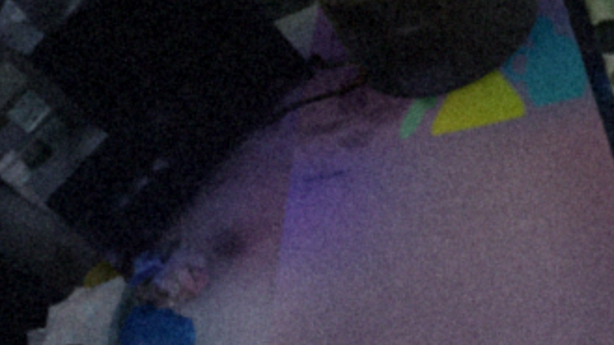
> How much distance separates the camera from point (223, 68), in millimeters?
Depth: 384 mm.
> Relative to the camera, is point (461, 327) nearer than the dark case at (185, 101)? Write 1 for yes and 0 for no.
1
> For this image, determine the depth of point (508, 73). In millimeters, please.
327 mm.
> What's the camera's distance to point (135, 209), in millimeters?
Estimated at 385 mm.
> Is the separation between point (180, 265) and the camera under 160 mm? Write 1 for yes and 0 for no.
0
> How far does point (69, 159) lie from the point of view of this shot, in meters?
Around 0.361 m.
